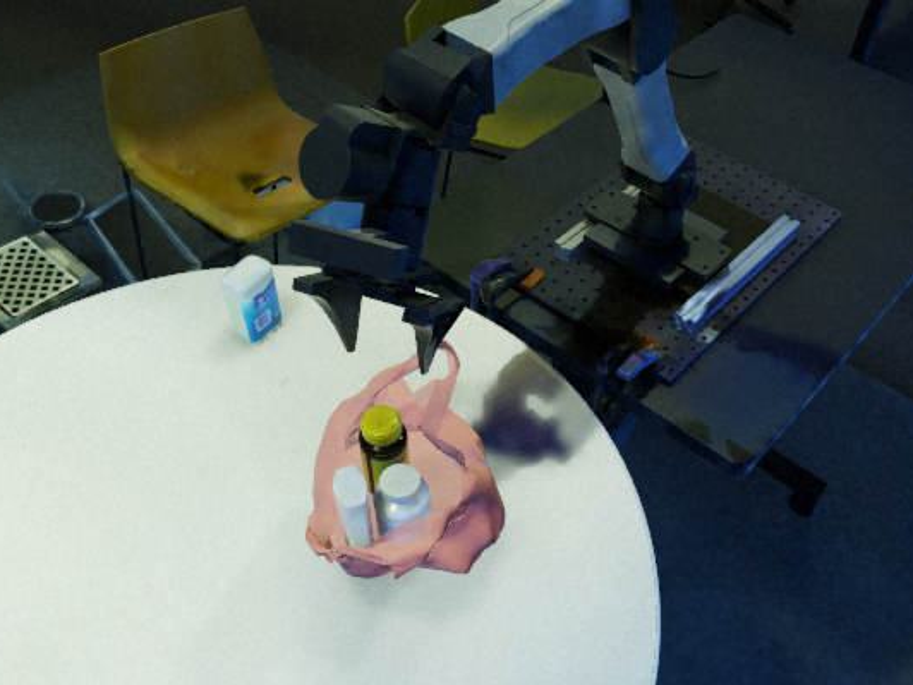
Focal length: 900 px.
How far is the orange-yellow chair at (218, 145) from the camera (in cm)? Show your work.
Actual size ≈ 43.6 cm
Opposite edges: (122, 168), (313, 123)
Size in the image = √((313 - 122)² + (168 - 123)²) = 196 px
Distance from the camera = focal length × actual size / size in the image = 900 × 43.6 / 196 = 200.2 cm
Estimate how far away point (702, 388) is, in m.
1.11
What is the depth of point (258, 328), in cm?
110.0
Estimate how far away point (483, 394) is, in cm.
107.0
